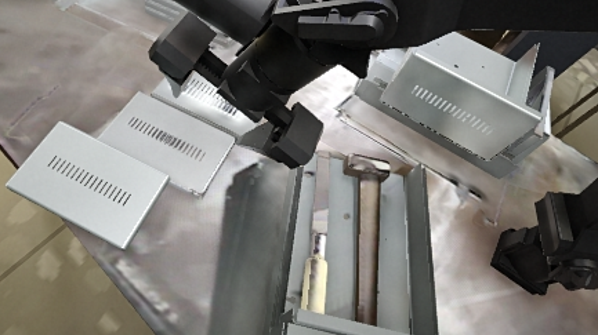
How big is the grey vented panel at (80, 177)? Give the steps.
Physical size ≈ 17.4 cm
Edges: (33, 152), (149, 214)
Apparent size = √((149 - 33)² + (214 - 152)²) = 132 px
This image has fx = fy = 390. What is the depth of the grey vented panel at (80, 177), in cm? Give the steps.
Depth = focal length · physical size / apparent size = 390 · 17.4 / 132 = 51.4 cm
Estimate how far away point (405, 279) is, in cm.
50.1
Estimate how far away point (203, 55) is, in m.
0.358
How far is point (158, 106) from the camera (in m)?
0.577
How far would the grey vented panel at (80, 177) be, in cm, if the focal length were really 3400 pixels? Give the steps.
Depth = focal length · physical size / apparent size = 3400 · 17.4 / 132 = 448.2 cm
